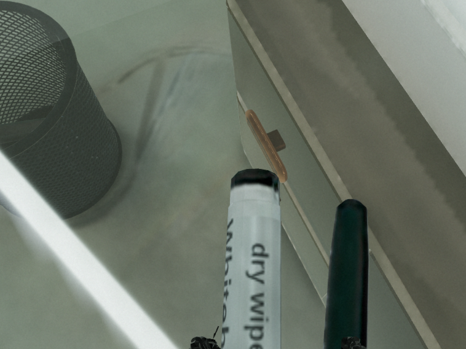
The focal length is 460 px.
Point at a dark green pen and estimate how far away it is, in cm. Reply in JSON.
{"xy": [350, 291], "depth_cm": 11.1}
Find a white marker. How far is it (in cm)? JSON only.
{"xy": [259, 192], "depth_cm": 11.8}
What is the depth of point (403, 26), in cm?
7.3
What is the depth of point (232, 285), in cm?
11.0
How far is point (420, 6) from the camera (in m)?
0.07
